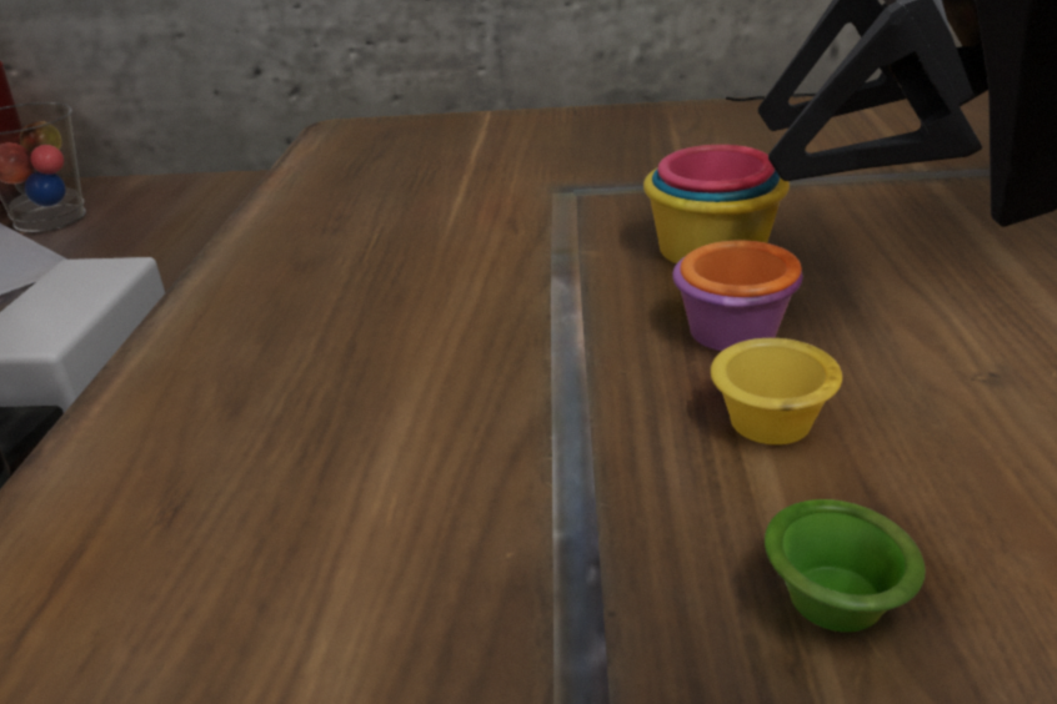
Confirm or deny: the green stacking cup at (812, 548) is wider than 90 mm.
Nope.
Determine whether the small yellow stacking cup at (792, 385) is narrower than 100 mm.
Yep.
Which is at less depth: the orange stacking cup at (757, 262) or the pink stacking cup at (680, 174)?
orange stacking cup
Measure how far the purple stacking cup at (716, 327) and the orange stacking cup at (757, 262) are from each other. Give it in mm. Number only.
51
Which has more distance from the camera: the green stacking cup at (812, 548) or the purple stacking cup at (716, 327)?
purple stacking cup
